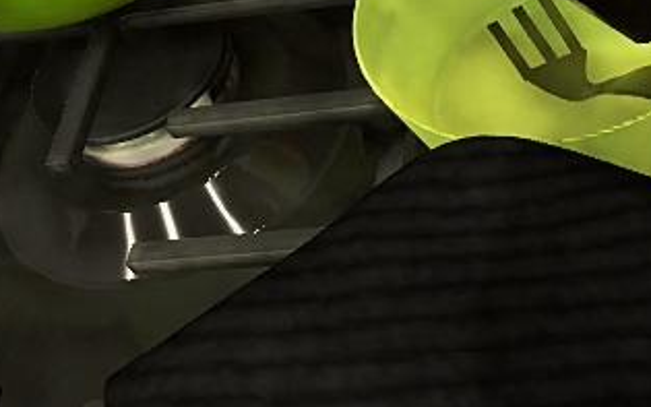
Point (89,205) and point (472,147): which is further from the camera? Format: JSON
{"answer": "point (89,205)"}
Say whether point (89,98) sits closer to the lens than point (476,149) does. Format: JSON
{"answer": false}
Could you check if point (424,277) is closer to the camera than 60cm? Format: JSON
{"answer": true}
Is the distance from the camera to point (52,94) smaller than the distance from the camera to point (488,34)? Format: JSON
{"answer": false}
